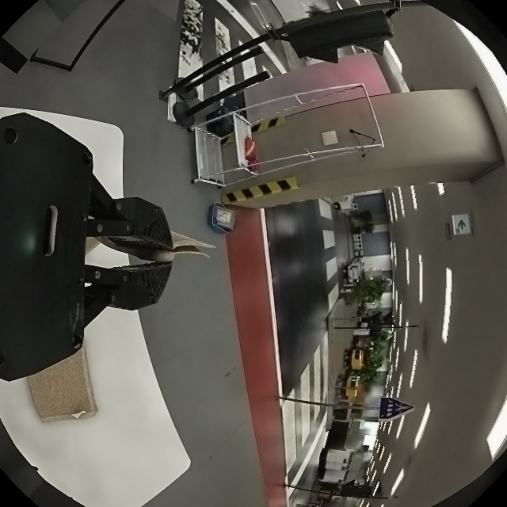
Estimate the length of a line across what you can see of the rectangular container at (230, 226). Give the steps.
True size ≈ 19.2 cm
Edge pixels: (221, 228), (226, 209)
Size in pixels = √((226 - 221)² + (228 - 209)²) = 20 px
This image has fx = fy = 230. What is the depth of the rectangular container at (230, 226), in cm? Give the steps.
Depth = focal length · true size / size in pixels = 230 · 19.2 / 20 = 220.8 cm
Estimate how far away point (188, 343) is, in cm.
169.1
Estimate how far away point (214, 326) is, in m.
1.993
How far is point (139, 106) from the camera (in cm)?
137.7
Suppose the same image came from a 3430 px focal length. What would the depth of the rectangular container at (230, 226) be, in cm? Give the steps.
Depth = focal length · true size / size in pixels = 3430 · 19.2 / 20 = 3292.8 cm
